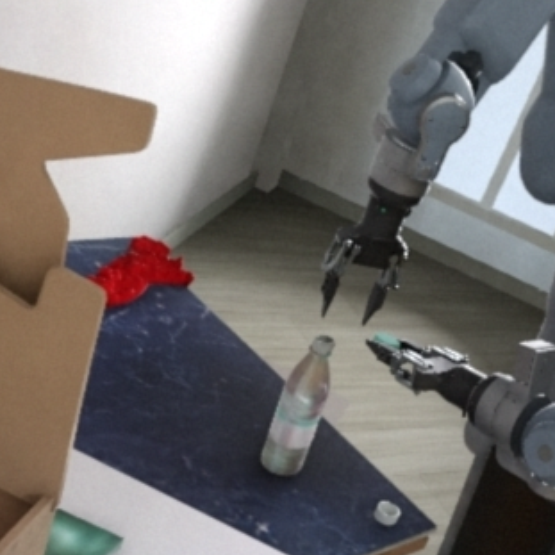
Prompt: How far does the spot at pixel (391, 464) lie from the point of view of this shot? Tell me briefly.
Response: I'd say 2.86m.

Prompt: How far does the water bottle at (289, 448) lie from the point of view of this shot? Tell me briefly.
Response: I'd say 1.40m.

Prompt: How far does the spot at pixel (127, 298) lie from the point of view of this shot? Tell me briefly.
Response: I'd say 1.69m.

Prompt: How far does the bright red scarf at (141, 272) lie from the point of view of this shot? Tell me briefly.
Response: I'd say 1.76m.

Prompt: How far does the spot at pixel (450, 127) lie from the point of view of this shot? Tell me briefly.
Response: I'd say 1.16m.

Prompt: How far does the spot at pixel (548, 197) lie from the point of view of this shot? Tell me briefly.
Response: I'd say 1.41m.

